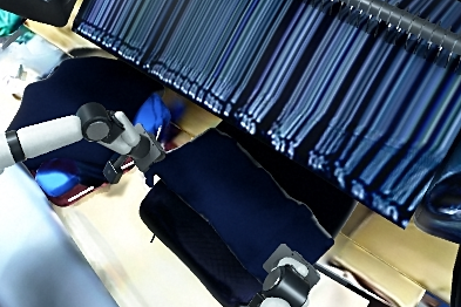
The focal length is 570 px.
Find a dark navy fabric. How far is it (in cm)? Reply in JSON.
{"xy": [239, 223], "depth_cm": 130.9}
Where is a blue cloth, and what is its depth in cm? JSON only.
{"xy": [48, 175], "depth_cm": 145.4}
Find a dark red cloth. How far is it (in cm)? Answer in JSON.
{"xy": [60, 200], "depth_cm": 146.4}
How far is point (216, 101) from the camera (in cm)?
95.7
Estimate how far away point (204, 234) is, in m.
1.338
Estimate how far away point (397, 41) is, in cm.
86.8
